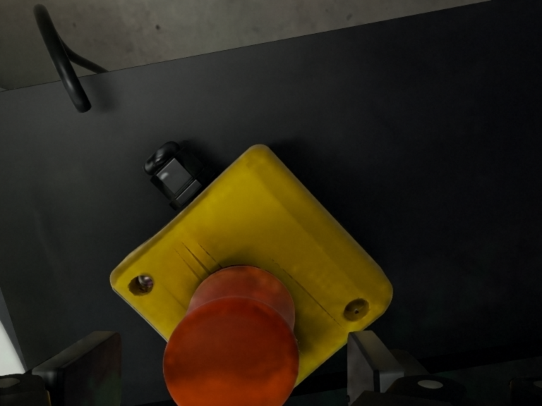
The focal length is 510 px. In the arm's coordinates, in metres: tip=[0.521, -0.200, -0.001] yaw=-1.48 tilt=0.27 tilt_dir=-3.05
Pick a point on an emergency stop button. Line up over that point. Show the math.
Emergency stop button: pixel (282, 311)
Going straight down, the gripper lands at: (241, 320)
Offset right in the image ≈ 0.013 m
Offset up in the image ≈ 0.009 m
Image right, in the arm's axes = (cos(yaw), sin(yaw)) = (cos(-1.48), sin(-1.48)) = (0.091, -0.996)
Image up, in the arm's axes = (-sin(yaw), cos(yaw)) = (0.996, 0.091)
Move = offset right * image right + offset up * image up = 0.013 * (0.091, -0.996) + 0.009 * (0.996, 0.091) = (0.010, -0.012) m
Goal = tip + move = (0.521, -0.200) + (0.010, -0.012) = (0.531, -0.212) m
Length of the move = sqrt(0.010^2 + (-0.012)^2) = 0.016 m
Lined up already (within 0.02 m)? 0.016 < 0.02, so yes
